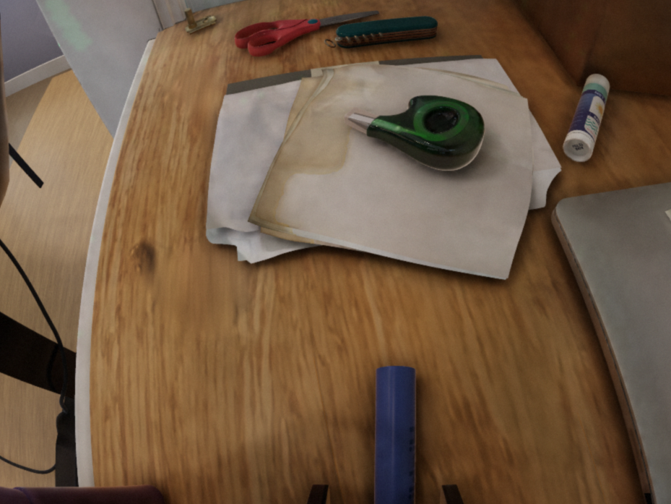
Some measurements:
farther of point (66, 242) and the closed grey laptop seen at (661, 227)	point (66, 242)
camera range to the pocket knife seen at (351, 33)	30.2 centimetres
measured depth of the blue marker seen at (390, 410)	16.5 centimetres
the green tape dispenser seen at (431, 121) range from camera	23.2 centimetres
